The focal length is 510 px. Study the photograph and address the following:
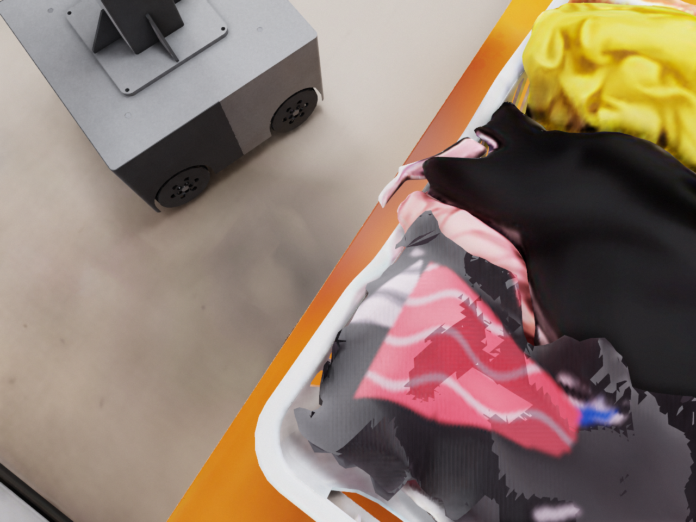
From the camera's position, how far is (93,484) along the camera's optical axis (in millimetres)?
1133

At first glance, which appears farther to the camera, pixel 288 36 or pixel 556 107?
pixel 288 36

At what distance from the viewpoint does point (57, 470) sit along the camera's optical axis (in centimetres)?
114.1

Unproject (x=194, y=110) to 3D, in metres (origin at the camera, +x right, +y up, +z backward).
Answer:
(-0.309, 0.304, -1.036)

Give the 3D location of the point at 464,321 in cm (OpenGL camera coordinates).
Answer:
(6.7, -3.5, -29.7)

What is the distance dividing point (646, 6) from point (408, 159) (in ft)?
0.756

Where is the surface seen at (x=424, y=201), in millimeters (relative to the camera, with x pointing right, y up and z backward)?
(52, 40, -348)

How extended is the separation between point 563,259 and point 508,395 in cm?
8.5

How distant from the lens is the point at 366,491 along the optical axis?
0.334 metres

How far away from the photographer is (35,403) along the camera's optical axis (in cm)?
117.9

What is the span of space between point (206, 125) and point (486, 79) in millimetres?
707

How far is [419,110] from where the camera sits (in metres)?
1.354

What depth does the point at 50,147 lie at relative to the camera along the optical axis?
1.341 meters

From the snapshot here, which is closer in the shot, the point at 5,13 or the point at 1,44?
the point at 5,13

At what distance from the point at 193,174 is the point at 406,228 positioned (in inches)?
37.72

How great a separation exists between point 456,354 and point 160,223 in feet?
3.725

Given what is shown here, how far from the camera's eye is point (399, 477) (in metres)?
0.300

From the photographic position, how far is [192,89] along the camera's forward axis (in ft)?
3.436

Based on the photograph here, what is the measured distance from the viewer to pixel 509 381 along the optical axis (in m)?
0.297

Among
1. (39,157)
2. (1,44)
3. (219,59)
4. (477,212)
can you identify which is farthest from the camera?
(1,44)

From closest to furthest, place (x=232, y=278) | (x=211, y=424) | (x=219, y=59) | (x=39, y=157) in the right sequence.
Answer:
1. (x=219, y=59)
2. (x=211, y=424)
3. (x=232, y=278)
4. (x=39, y=157)

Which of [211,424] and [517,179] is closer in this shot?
[517,179]

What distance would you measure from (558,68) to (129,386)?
3.743ft
